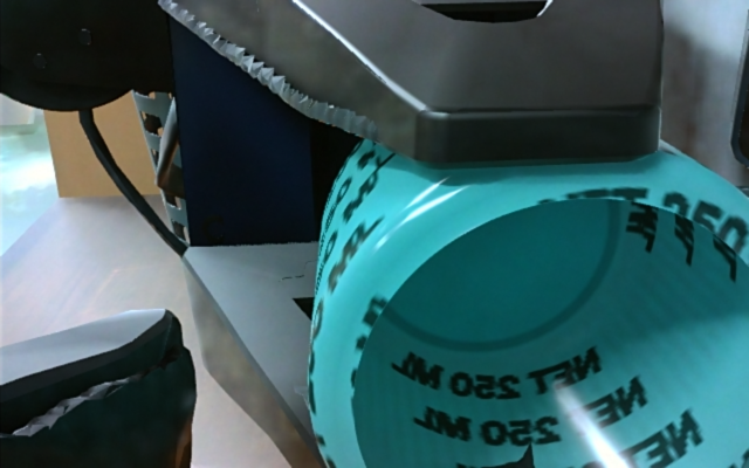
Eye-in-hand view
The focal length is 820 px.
Sideways and up-down adjustment to point the claw at the point at (281, 48)? Round it. -> Aligning the claw with the point at (281, 48) in the gripper's frame takes 2cm to the left and 3cm up.
In which direction and by how much should the end effector translate sideways to align with the point at (68, 97)? Round it. -> Measured sideways from the fingers, the position of the point at (68, 97) is 9cm to the left.
From the fingertips, how far forward (along the gripper axis) is the point at (68, 97)? Round it. -> Ignoring sideways offset, the point at (68, 97) is ahead of the fingertips along the gripper's pointing direction by 14cm.
How far ahead of the fingertips, along the approach axis, is the point at (431, 268)? Round it. -> The forward offset of the point at (431, 268) from the gripper's fingertips along the approach axis is 1cm.
